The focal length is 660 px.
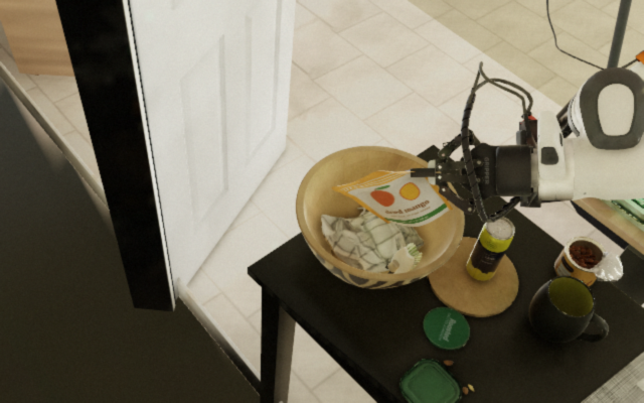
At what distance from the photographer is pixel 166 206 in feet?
5.628

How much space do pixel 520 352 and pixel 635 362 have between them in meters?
0.214

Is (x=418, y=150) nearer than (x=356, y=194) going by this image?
No

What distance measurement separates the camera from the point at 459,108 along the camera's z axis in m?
2.732

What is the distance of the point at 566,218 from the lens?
2.402 m

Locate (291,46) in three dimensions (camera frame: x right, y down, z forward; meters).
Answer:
(-0.099, -0.498, 2.119)

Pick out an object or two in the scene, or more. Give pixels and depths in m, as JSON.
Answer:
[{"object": "green disc", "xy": [454, 330], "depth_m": 1.224}, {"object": "black mug", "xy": [561, 316], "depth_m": 1.148}, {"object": "opened can", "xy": [611, 263], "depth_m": 1.273}, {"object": "door", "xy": [229, 92], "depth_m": 1.806}, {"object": "drink can", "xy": [502, 230], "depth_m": 1.200}]

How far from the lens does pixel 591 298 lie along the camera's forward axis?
1.182 m

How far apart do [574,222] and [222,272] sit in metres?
1.276

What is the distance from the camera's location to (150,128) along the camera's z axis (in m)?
1.475

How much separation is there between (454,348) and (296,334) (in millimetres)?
889

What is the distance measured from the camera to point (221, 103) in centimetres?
180.3

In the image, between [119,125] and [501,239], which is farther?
[119,125]

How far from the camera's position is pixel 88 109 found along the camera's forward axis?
1385 mm

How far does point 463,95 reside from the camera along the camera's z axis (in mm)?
2786

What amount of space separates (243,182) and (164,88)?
0.769 metres

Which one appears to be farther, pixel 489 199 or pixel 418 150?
pixel 418 150

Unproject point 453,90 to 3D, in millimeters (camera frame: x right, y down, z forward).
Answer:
(560, -474, 2801)
